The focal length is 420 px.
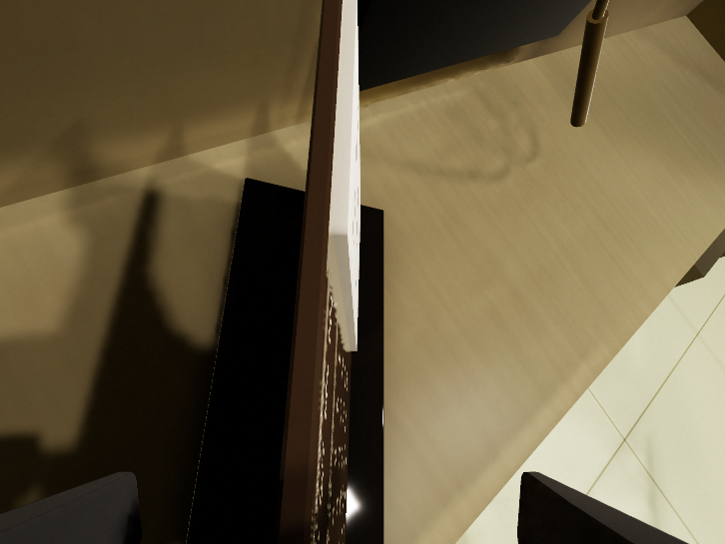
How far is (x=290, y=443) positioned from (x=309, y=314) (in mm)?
20

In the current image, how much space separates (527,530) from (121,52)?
180mm

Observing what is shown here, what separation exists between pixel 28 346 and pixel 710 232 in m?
0.509

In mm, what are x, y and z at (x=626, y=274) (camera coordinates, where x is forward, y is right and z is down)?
(316, 200, 2)

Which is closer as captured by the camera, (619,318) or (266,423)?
(266,423)

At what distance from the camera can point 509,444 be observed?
0.223m

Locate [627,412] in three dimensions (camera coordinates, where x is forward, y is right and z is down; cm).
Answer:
(119.2, 76.1, 40.4)

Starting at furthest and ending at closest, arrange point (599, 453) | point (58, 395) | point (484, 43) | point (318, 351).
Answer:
point (599, 453)
point (484, 43)
point (58, 395)
point (318, 351)

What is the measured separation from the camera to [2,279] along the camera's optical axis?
0.549 ft

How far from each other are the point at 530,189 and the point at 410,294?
5.69 inches

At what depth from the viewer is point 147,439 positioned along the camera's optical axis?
0.540 feet

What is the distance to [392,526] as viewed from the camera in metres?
0.186

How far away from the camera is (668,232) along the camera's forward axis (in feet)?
1.182

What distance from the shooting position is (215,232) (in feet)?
0.680

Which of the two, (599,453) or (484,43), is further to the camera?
(599,453)

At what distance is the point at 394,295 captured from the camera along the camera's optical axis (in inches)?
9.13

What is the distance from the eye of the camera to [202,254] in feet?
0.659

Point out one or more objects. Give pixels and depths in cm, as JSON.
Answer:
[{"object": "desk calendar", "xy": [326, 393], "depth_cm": 7.6}]
